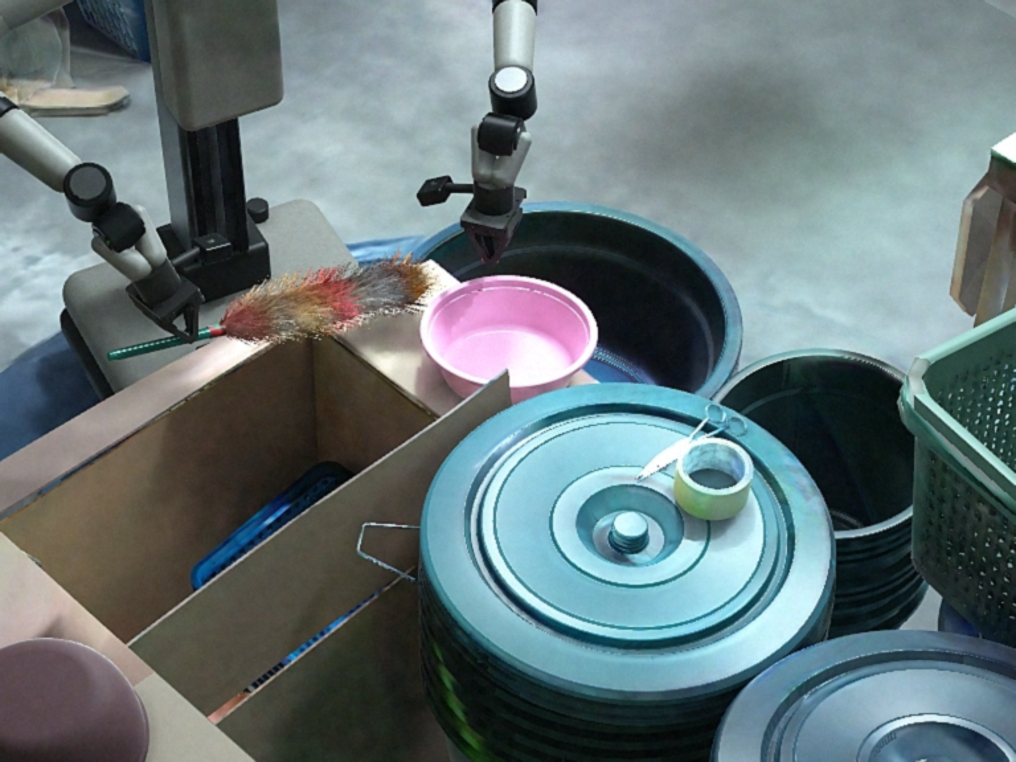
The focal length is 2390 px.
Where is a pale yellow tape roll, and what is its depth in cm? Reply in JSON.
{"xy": [713, 455], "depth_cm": 297.9}
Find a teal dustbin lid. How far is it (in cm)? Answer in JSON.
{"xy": [561, 490], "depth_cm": 297.0}
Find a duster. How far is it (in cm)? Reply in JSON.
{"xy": [296, 308], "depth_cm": 331.6}
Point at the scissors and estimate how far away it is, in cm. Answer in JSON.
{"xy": [670, 453], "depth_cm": 301.0}
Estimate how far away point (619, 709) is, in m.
2.770
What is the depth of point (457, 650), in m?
2.888
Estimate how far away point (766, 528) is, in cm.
293.1
